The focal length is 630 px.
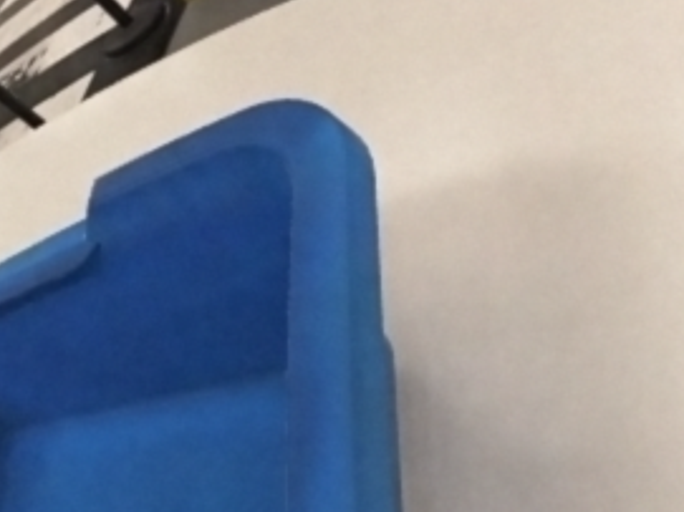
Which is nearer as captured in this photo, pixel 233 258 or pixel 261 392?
pixel 233 258

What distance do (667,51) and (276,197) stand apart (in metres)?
0.147

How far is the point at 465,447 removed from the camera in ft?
0.504

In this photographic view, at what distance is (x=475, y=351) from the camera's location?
167 mm

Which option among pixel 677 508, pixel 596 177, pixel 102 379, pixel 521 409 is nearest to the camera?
pixel 677 508

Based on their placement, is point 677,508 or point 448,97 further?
point 448,97

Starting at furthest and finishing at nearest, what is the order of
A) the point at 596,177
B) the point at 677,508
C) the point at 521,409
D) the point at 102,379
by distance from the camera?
the point at 102,379, the point at 596,177, the point at 521,409, the point at 677,508

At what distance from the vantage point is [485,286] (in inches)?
6.95

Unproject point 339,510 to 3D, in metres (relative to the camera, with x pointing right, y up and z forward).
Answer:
(0.000, -0.033, 0.077)

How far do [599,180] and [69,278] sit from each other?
156 millimetres

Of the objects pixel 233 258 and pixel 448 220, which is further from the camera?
pixel 448 220

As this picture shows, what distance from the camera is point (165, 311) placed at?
17.3 centimetres

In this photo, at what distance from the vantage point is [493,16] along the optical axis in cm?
24.0

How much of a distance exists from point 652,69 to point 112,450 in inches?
9.03

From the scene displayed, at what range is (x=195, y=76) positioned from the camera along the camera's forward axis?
0.328 m

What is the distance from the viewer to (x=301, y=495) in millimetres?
80

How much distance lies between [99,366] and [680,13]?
0.238 metres

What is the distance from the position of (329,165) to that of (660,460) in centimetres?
9.9

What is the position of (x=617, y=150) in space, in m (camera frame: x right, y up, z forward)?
(0.083, 0.035, 0.180)

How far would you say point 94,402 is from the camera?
0.718 feet

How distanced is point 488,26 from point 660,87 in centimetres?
7.8

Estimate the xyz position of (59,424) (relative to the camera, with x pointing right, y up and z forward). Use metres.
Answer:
(-0.115, -0.065, 0.232)

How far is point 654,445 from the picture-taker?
0.430ft
